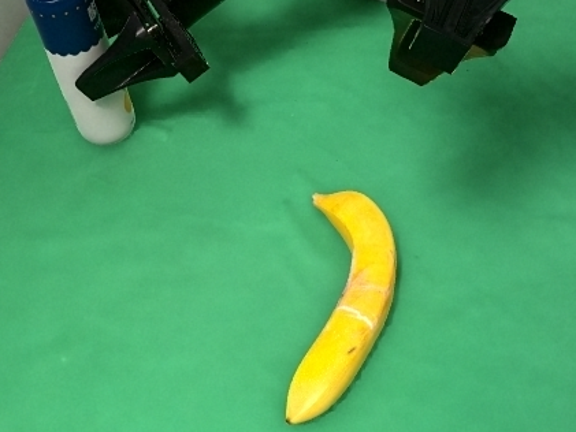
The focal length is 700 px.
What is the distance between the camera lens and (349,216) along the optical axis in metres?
0.51

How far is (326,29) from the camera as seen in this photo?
0.68 metres

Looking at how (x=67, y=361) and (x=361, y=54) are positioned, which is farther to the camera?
(x=361, y=54)

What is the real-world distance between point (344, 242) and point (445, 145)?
0.13 metres

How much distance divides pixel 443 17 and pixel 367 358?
10.36 inches

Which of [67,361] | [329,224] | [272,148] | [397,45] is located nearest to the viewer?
[397,45]

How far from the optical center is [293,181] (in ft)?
1.86

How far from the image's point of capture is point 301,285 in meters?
0.51

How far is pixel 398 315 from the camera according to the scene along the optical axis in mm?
489

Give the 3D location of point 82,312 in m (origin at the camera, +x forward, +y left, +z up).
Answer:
(0.501, 0.147, -0.069)

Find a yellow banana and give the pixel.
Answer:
[348, 331]

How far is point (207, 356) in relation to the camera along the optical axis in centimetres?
47.6

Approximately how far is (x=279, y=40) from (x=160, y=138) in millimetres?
164

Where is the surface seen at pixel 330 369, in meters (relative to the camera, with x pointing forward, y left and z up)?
(0.437, -0.026, -0.096)

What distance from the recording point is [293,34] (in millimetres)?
680

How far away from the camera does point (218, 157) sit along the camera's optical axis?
58.7 centimetres

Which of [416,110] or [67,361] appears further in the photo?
[416,110]

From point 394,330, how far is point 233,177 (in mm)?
186
